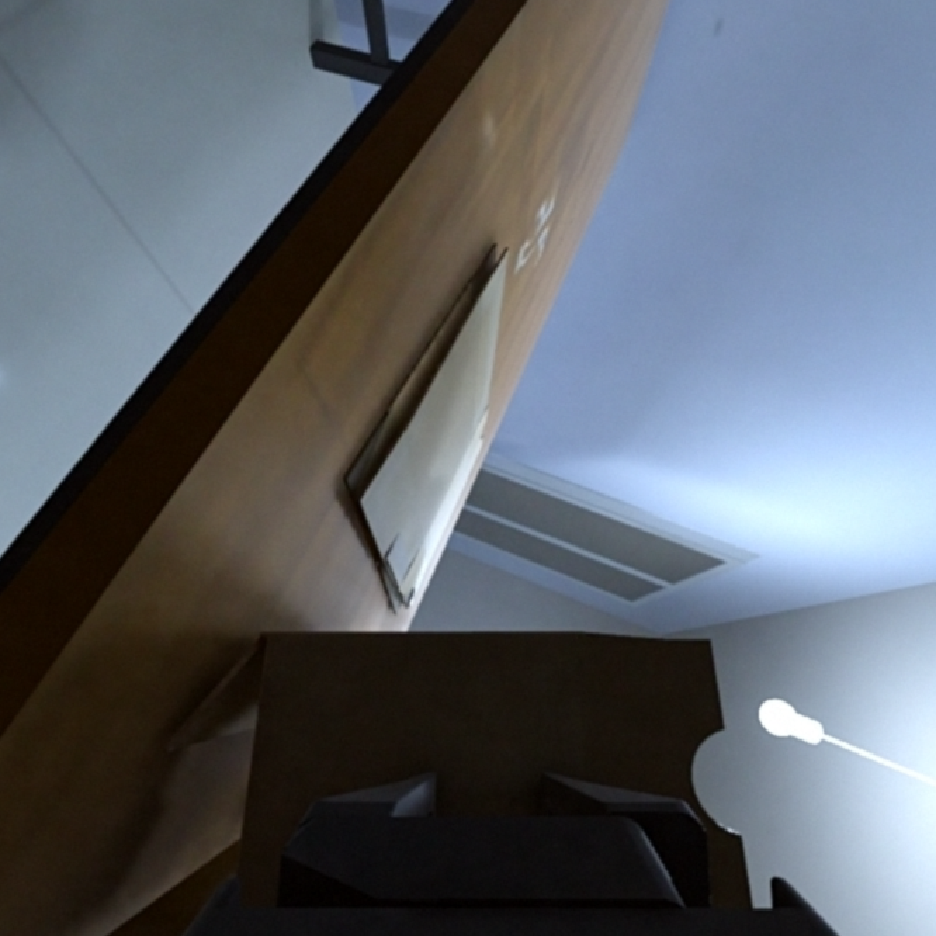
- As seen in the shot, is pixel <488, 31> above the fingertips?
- Yes.
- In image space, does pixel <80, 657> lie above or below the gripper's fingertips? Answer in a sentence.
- In the picture, pixel <80, 657> is above the gripper's fingertips.
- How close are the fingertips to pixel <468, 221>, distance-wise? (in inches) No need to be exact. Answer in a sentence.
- Distance from the claw tips to pixel <468, 221> is estimated at 12 in.
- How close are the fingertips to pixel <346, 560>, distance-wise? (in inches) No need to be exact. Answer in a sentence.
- Distance from the claw tips to pixel <346, 560> is estimated at 7 in.
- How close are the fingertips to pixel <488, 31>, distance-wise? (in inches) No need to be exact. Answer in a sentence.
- Distance from the claw tips to pixel <488, 31> is estimated at 14 in.
